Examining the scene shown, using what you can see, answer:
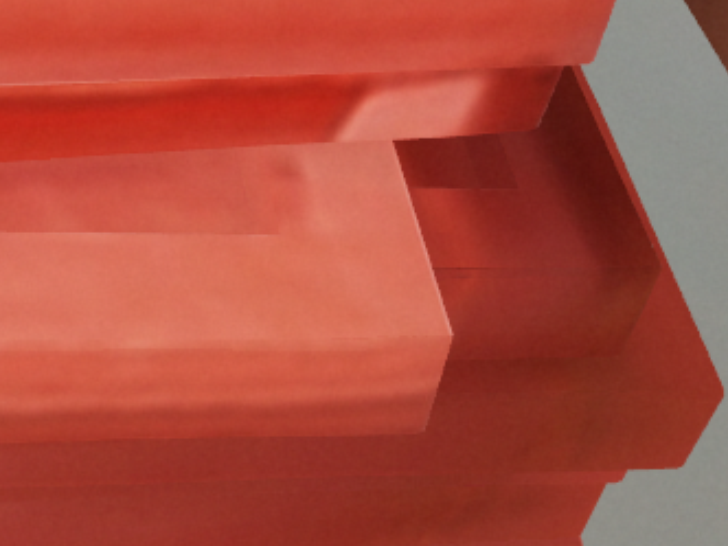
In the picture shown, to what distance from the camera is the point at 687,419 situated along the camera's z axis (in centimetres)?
29.4

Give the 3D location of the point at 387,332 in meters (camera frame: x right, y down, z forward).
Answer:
(0.003, 0.008, 0.216)

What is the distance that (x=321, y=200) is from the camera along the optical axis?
232 mm

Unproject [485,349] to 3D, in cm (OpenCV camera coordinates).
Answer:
(2.1, 1.3, 28.1)

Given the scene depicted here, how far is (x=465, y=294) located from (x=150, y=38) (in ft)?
0.27

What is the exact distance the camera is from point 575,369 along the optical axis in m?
0.29

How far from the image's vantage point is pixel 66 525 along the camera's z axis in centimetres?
31.1

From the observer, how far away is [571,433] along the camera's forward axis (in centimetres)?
29.0

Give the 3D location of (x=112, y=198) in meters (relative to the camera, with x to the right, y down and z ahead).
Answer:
(-0.037, -0.011, 0.239)

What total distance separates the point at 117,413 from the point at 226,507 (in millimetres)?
104

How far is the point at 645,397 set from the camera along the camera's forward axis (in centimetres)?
28.7

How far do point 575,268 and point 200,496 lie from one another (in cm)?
9.0

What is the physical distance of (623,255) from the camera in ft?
0.90

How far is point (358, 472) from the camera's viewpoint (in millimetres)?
288

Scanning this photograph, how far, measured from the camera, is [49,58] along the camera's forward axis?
0.20m

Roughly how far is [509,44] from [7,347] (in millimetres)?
81

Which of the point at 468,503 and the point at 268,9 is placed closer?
the point at 268,9

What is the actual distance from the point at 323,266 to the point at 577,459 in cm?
9.4

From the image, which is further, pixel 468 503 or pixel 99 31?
pixel 468 503

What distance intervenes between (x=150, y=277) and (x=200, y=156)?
0.133 ft
